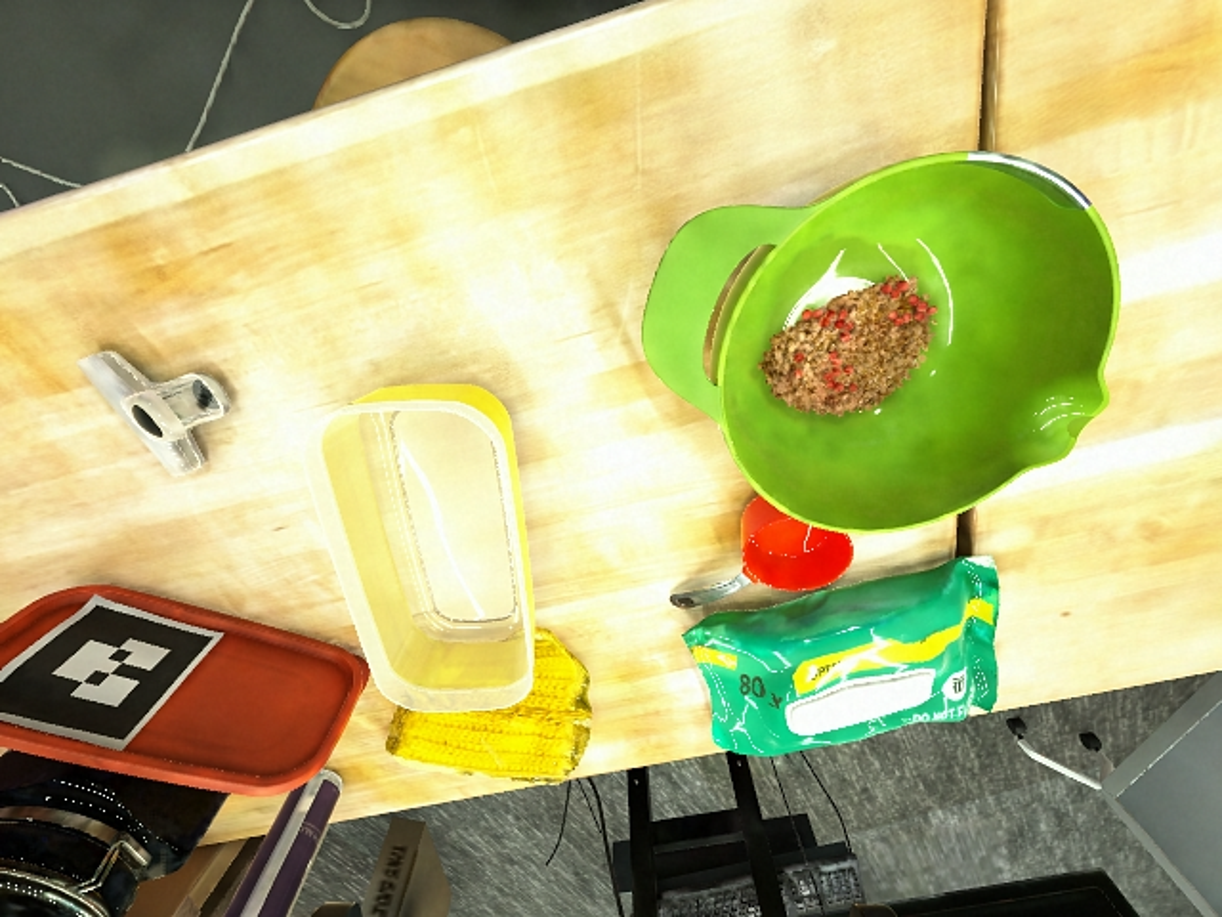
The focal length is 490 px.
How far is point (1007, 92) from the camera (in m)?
0.265
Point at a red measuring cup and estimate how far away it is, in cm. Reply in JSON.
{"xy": [785, 564], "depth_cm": 38.4}
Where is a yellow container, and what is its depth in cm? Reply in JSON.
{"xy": [449, 556], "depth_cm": 38.8}
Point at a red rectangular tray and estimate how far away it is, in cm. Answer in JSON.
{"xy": [243, 681], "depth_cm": 38.3}
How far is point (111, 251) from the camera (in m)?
0.290
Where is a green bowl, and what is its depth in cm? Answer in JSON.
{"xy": [940, 457], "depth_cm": 30.3}
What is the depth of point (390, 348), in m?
0.318
